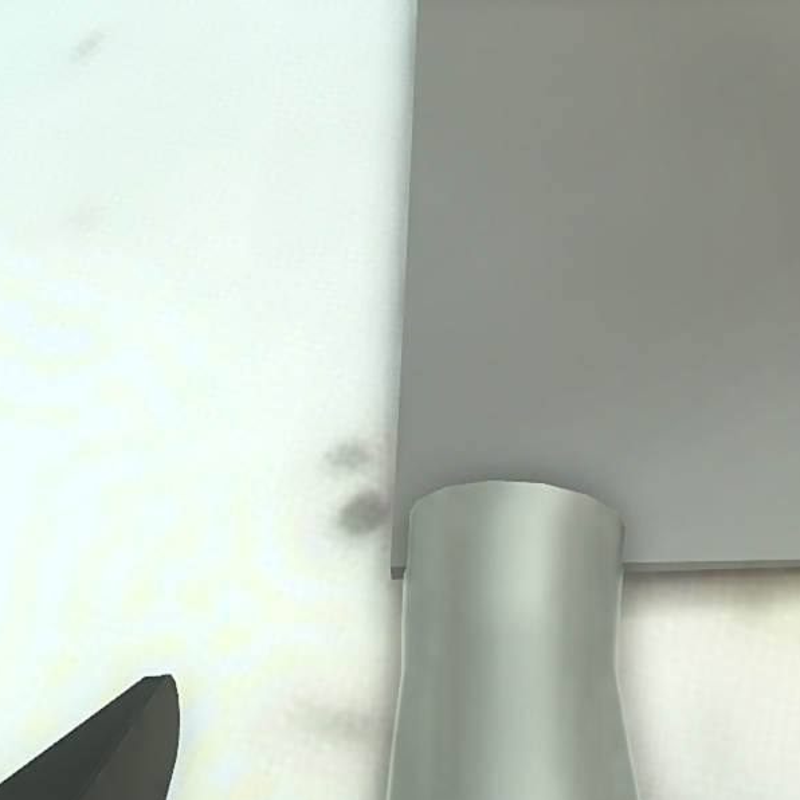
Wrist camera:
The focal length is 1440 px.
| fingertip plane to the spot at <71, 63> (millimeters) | 124 |
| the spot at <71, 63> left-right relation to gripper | left |
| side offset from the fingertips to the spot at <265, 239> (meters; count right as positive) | -0.03 |
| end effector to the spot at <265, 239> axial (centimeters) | 9 |
